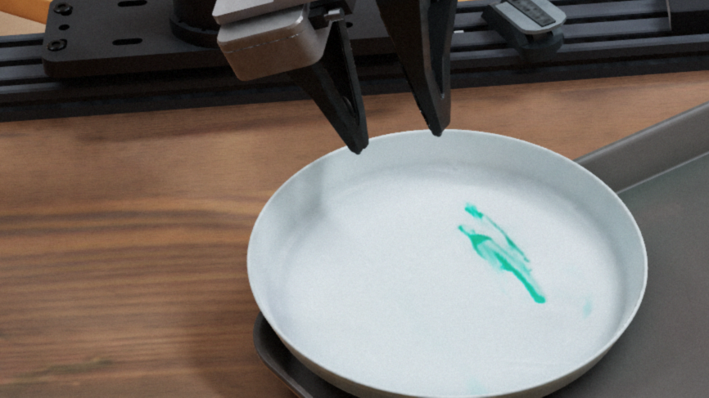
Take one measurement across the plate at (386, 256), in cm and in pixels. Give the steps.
True size ≈ 18.5 cm
Edges: (247, 263), (647, 263)
Size in pixels = 647 - 247 = 400 px
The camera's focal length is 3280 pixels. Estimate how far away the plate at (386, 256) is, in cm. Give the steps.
Distance = focal length · true size / size in pixels = 3280 · 18.5 / 400 = 151.7 cm
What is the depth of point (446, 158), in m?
1.588
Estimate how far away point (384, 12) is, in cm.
145.5
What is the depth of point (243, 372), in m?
1.520
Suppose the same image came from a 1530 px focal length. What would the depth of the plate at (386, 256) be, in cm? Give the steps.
Distance = focal length · true size / size in pixels = 1530 · 18.5 / 400 = 70.8 cm
